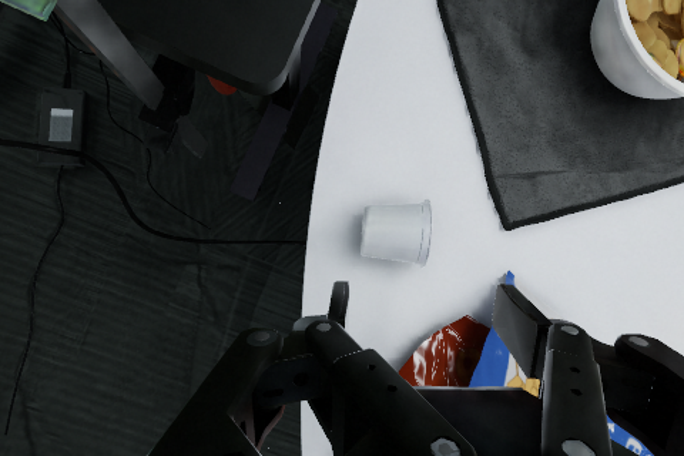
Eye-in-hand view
Is the small white cup at x=405, y=228 less than 20cm from where the fingers end? Write 1 for yes and 0 for no. -> 1
To line the hand up with the point at x=582, y=136, how far left or right, and how far up or down? -> right: 17cm, up: 7cm
Q: Based on the wrist camera image, which vertical direction must the end effector shift to point directly at the point at x=539, y=124? -> up
gap between jaw tips and the point at x=555, y=161? -> 22cm
